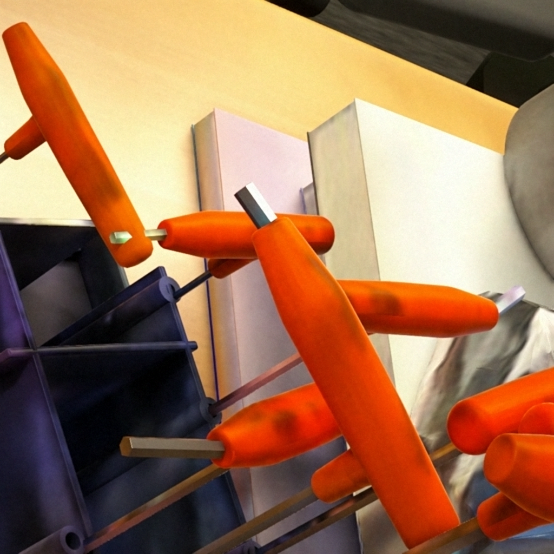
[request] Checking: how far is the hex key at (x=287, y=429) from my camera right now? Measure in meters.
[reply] 0.548 m
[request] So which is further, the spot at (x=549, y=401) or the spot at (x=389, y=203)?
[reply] the spot at (x=389, y=203)
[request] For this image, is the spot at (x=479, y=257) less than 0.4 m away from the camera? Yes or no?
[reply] no
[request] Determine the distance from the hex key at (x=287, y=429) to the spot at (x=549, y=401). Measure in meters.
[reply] 0.078 m
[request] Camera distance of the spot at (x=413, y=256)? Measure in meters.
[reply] 0.771 m
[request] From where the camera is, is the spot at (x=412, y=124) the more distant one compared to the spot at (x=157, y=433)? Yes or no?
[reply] yes
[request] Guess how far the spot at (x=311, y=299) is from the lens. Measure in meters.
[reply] 0.538 m
